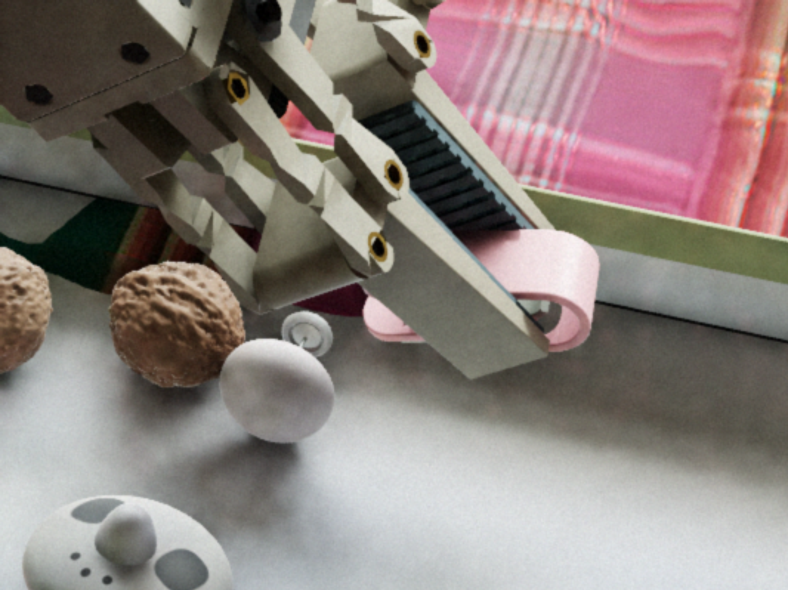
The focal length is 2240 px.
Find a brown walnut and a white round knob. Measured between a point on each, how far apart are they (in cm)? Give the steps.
Brown walnut: at (185, 303), depth ≈ 49.9 cm
White round knob: at (275, 370), depth ≈ 49.1 cm
Difference across the image ≈ 2.5 cm
Depth difference = 49.9 − 49.1 = 0.8 cm
Distance = √(difference across the image² + depth difference²) = √(2.5² + 0.8²) = 2.6 cm
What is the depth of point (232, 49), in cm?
40.7
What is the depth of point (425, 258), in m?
0.45
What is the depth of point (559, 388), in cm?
51.7
